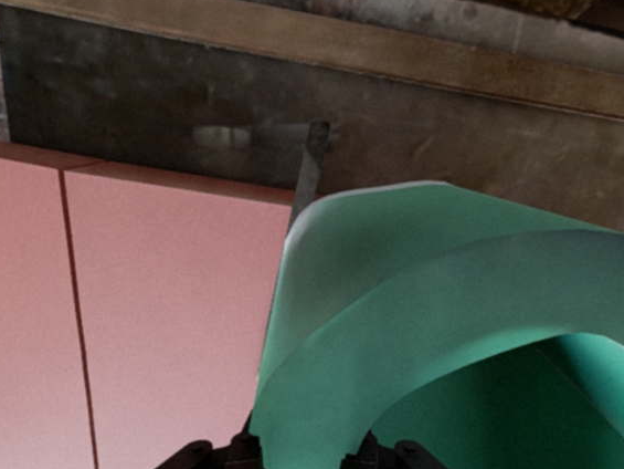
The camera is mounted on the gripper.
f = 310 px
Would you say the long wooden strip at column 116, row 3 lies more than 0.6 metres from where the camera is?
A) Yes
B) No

B) No

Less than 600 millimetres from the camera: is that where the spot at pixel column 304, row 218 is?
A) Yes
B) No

A) Yes

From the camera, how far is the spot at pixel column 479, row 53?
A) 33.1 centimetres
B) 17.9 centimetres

A) 33.1 centimetres

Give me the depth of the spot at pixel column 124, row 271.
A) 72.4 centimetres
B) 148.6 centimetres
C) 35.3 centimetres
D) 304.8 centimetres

C) 35.3 centimetres

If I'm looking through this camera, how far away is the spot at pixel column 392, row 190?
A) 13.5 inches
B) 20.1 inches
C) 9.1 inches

C) 9.1 inches

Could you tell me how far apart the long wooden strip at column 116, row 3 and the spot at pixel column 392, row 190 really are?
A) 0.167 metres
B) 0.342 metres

B) 0.342 metres

